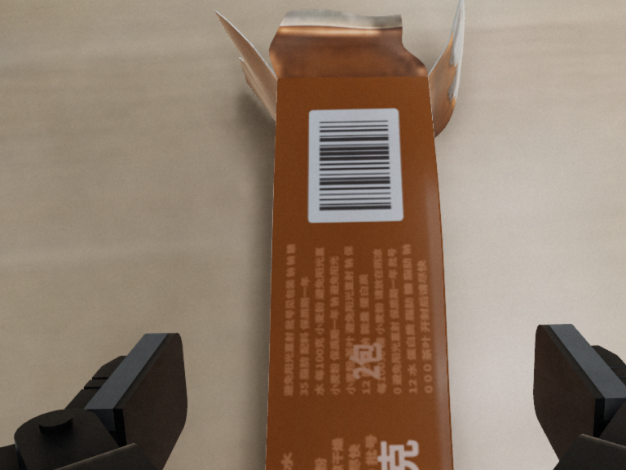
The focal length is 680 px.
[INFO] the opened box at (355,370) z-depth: 0.184 meters
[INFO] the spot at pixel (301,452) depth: 0.177 meters
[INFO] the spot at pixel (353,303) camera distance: 0.190 meters
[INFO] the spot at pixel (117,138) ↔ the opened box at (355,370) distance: 0.149 meters
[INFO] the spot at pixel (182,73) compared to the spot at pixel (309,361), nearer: The spot at pixel (309,361)
